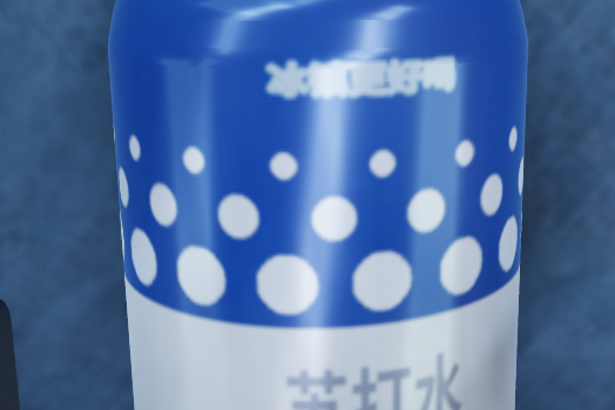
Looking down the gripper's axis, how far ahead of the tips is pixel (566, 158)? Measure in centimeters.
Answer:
Still 5.8cm.
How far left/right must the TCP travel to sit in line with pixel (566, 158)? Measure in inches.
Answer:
Roughly 1.8in right.
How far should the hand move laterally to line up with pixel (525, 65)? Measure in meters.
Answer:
0.029m right to line up with pixel (525, 65).
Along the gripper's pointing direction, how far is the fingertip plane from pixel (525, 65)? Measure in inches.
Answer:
I'd say 0.6in.
